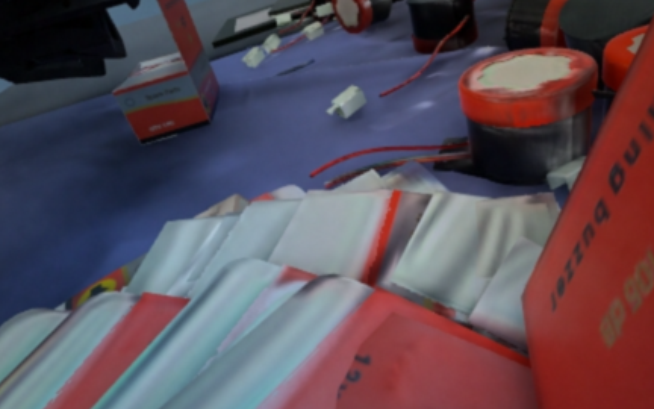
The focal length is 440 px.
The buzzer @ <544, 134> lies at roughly 0.16 m from the camera.
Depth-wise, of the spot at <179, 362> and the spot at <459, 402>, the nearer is the spot at <459, 402>.
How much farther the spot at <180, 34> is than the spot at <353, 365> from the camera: 0.24 m.
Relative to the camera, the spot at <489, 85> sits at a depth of 0.17 m.
